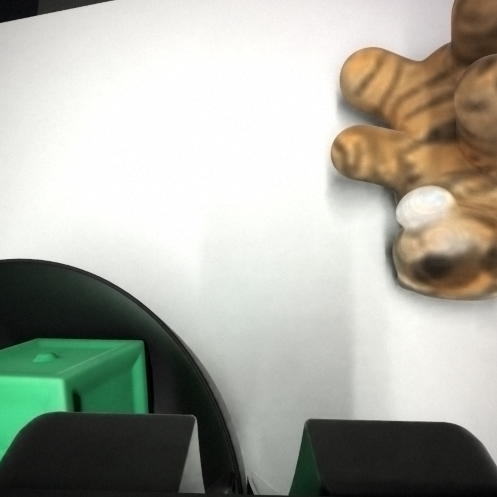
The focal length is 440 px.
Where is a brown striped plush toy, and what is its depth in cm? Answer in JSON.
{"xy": [475, 142], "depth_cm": 18.3}
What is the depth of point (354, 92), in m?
0.234
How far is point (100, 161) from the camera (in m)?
0.296
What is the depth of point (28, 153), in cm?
31.0
